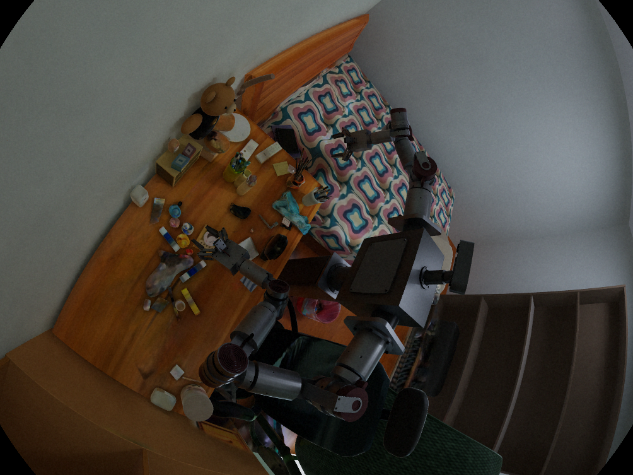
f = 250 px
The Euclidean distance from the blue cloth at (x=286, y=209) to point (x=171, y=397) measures 89 centimeters.
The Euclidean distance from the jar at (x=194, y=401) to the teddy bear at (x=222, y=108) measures 94 centimeters.
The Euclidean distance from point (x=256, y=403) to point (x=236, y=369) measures 87 centimeters.
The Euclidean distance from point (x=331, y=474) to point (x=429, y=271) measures 106 centimeters.
